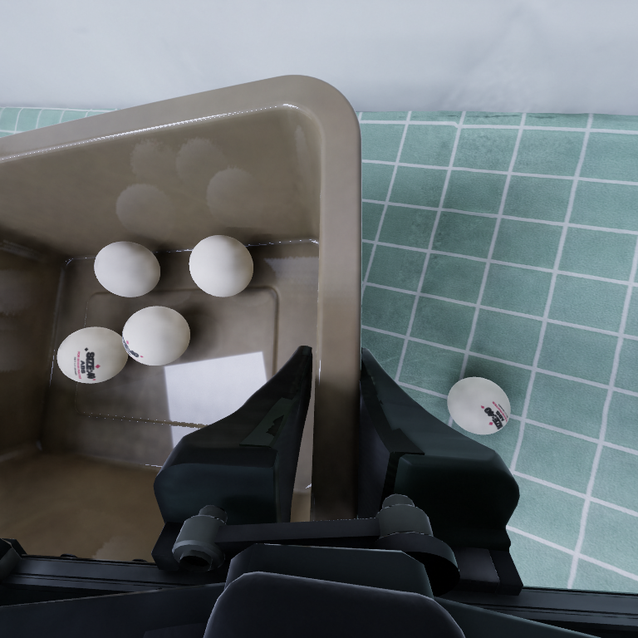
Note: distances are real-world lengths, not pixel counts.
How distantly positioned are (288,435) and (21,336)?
0.279 meters

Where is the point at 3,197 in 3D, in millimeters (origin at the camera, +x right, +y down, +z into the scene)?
(-200, -77, 181)

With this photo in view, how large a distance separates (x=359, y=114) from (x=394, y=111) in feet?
0.112

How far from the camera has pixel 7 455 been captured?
218 mm

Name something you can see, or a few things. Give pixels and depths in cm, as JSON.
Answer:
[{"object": "white table tennis ball", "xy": [480, 415], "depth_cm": 19.0}]

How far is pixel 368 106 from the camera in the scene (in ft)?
0.932

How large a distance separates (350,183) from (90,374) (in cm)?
20.6

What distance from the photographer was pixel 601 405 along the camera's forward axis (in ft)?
0.674

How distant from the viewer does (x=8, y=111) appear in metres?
0.439

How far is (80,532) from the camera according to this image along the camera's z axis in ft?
0.503

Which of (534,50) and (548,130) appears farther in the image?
(548,130)

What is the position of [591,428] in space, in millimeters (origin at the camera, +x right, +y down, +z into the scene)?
(196, 78, 204)

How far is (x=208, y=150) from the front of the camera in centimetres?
13.6

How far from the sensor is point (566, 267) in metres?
0.224

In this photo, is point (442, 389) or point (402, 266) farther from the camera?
point (402, 266)

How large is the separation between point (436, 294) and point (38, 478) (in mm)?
329

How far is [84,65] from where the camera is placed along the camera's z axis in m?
0.325
